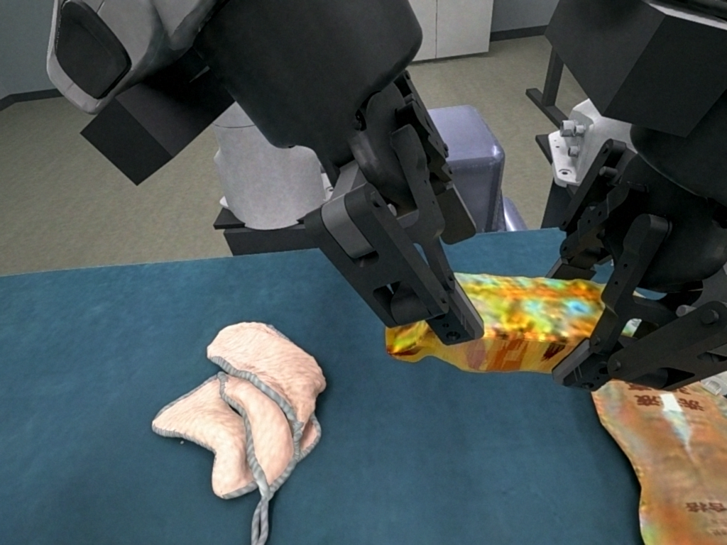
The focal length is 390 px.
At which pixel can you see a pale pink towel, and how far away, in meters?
(247, 438), 0.310 meters

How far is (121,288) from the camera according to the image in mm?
486

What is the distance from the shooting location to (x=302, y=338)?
397mm

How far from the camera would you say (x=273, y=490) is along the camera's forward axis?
0.935 feet

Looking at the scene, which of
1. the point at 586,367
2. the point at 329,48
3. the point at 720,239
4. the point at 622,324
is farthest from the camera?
the point at 586,367

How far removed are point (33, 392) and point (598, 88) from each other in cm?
51.1

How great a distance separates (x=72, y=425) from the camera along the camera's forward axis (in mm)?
353

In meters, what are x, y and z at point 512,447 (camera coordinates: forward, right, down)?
(0.298, 0.115, 0.135)

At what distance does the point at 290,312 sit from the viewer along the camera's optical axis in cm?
42.5

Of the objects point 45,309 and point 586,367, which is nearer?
point 586,367

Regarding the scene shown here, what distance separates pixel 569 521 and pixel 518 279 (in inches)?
6.69

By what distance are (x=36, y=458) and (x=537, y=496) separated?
16.12 inches

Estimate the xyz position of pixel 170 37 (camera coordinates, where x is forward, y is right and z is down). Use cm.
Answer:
(12.3, -6.1, -7.5)

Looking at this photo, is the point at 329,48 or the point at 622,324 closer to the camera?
the point at 329,48

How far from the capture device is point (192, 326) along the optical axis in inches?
16.77

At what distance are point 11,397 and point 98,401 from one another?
0.098 m

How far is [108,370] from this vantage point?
394mm

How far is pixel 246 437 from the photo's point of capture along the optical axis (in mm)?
312
